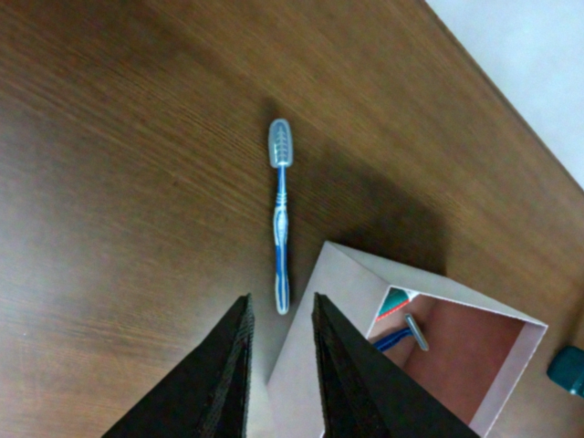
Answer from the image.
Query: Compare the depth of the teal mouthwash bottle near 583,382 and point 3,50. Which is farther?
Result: I'd go with the teal mouthwash bottle near 583,382.
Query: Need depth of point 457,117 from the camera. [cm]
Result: Roughly 24.8 centimetres from the viewpoint.
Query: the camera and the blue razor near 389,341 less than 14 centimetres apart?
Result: no
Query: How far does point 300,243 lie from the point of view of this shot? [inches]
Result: 8.8 inches from the camera.
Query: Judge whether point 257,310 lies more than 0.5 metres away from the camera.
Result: no
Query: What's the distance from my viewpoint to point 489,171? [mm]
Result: About 280 millimetres.
